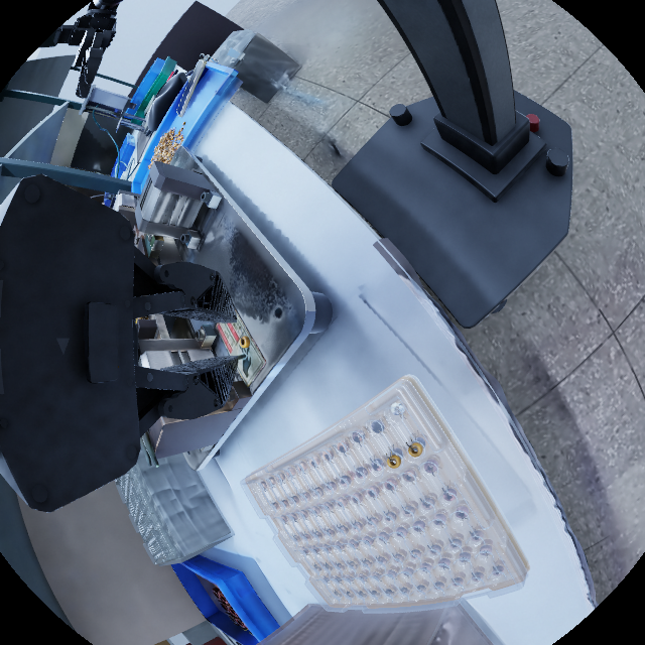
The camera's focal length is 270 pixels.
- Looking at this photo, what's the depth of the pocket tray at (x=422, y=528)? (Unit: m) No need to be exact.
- The pocket tray at (x=422, y=528) sits about 0.15 m away.
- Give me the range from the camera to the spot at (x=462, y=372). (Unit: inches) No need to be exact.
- Its depth is about 6 in.
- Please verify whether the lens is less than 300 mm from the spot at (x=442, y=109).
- Nope.
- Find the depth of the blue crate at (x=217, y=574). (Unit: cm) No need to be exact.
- Somewhere near 31 cm.
